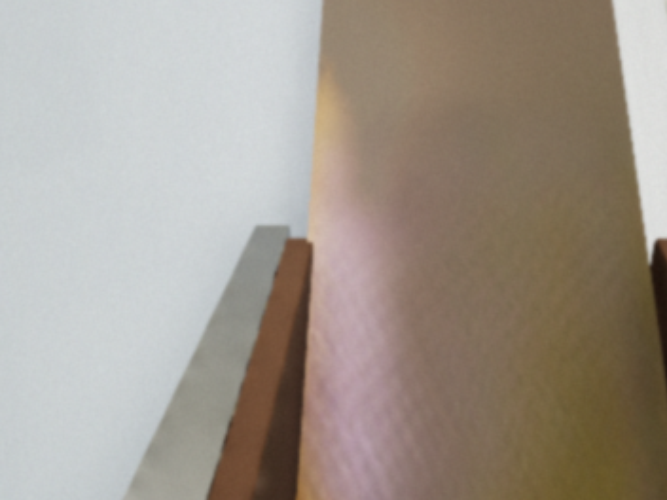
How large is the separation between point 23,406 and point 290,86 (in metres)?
0.06

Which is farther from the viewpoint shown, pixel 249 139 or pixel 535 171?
pixel 249 139

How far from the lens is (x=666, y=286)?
80 millimetres

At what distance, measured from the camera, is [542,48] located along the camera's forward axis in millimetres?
95

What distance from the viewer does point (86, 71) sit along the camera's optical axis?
13.3 cm

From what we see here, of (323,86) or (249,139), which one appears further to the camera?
(249,139)

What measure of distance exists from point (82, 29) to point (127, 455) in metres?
0.07

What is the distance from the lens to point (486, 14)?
9.8 cm

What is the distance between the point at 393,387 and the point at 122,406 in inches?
1.76

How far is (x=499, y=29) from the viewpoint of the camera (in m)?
0.10

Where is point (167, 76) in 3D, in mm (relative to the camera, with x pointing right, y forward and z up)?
(-26, 131, 28)

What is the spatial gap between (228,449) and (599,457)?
3.6 cm

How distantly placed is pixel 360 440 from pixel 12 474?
5.2cm

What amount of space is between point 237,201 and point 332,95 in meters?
0.03

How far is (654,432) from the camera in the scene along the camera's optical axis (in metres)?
0.07

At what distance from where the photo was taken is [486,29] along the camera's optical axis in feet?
0.32

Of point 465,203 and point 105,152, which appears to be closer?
point 465,203

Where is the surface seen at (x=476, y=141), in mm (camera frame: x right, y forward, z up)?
(16, 90, 13)

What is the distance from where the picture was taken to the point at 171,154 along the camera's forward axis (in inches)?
4.90

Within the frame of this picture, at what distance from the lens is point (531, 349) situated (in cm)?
7.9

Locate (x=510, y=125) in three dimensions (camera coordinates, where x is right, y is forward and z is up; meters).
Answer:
(0.021, 0.091, 0.014)
